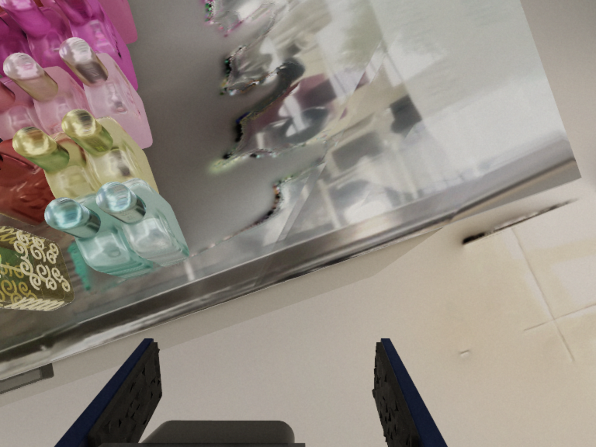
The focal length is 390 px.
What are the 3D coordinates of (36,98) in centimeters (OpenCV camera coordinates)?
(-20.2, -9.7, 30.2)

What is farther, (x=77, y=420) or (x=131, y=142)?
(x=131, y=142)

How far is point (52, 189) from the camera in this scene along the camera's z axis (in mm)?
293

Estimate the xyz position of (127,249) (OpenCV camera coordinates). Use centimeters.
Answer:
(-13.1, 2.0, 30.1)

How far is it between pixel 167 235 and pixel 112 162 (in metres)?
0.069

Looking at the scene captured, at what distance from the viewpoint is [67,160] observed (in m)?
0.293

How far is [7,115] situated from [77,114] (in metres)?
0.087

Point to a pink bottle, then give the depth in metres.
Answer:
(108, 95), 0.311 metres

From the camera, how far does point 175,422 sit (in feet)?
0.216

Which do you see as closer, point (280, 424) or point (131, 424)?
point (280, 424)

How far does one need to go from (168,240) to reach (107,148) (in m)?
0.082

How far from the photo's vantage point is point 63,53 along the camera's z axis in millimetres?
280

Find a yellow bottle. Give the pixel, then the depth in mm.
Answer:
(127, 161), 305 mm

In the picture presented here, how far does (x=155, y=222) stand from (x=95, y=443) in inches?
7.62

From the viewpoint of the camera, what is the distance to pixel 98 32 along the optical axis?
0.329 m

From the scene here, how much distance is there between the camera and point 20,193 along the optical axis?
12.54 inches

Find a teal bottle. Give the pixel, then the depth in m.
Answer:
(162, 244), 0.293 m

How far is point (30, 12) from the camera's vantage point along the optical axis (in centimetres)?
30.3

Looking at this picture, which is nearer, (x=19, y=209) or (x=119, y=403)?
(x=119, y=403)

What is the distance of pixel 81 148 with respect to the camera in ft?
1.038
